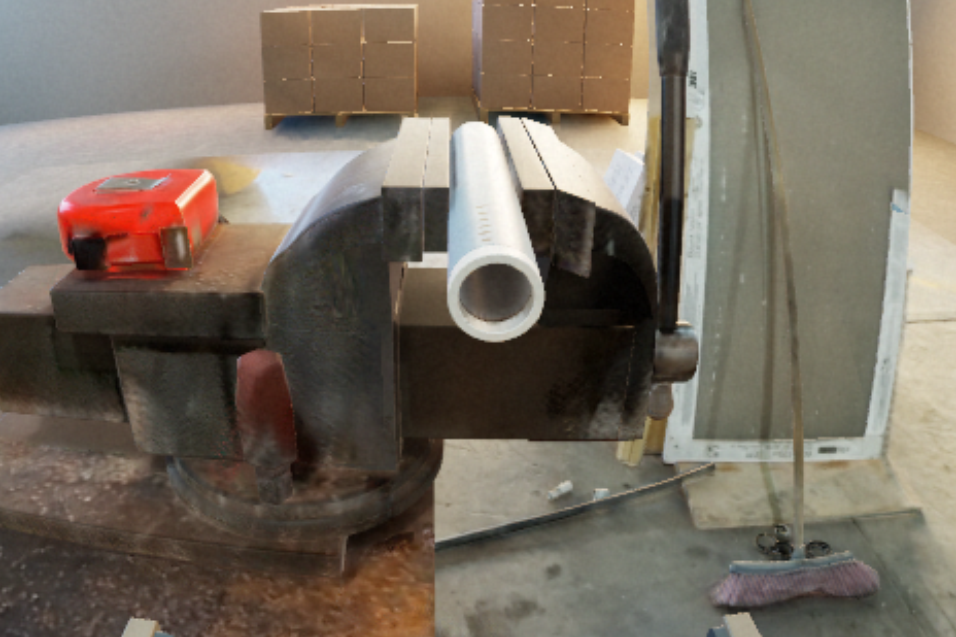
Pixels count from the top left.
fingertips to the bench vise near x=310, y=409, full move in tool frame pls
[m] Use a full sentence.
In the end effector's own frame, reaching the bench vise near x=310, y=409 takes a move of 0.056 m left, 0.095 m down and 0.201 m forward.

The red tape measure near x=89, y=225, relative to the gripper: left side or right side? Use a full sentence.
With respect to the fingers, the red tape measure is located on the left.

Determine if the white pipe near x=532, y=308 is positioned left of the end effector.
No.

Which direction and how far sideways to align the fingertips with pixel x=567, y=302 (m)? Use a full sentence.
Lining my fingers up with pixel x=567, y=302 takes a sideways move of 0.060 m right.

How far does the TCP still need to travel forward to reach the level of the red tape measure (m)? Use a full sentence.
The axial distance from the jaws to the red tape measure is 0.217 m.

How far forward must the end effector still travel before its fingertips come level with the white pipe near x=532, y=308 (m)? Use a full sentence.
Only counting the approach direction, the white pipe near x=532, y=308 is forward of the fingertip plane by 0.102 m.

